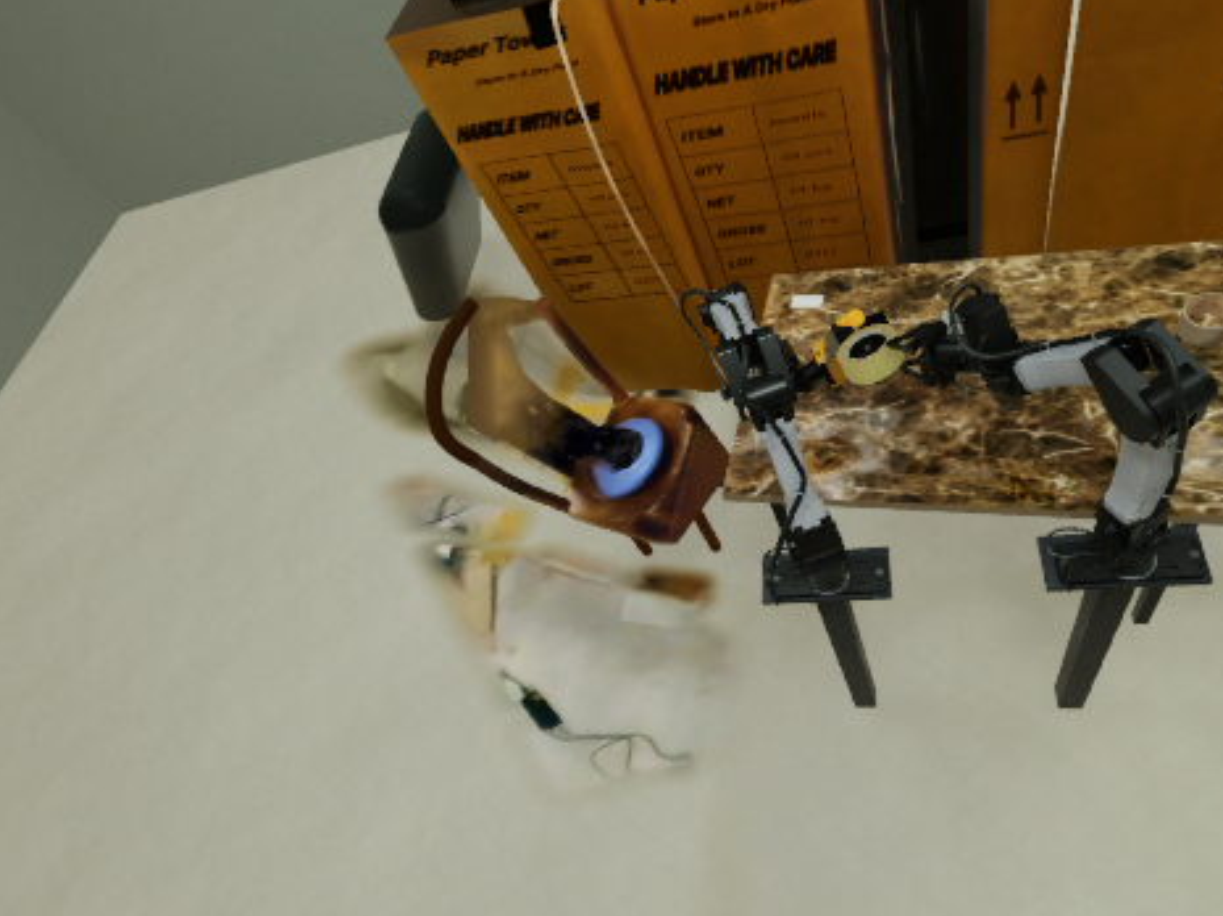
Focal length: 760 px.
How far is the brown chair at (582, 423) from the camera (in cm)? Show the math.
Actual size ~ 80.1 cm
Edges: (436, 340), (710, 497)
Size in pixels = sqrt((710 - 436)**2 + (497 - 340)**2) = 316 px
Depth = focal length * actual size / size in pixels = 760 * 80.1 / 316 = 192.6 cm
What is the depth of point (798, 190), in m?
1.82
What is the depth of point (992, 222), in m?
1.78
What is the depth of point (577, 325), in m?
2.44
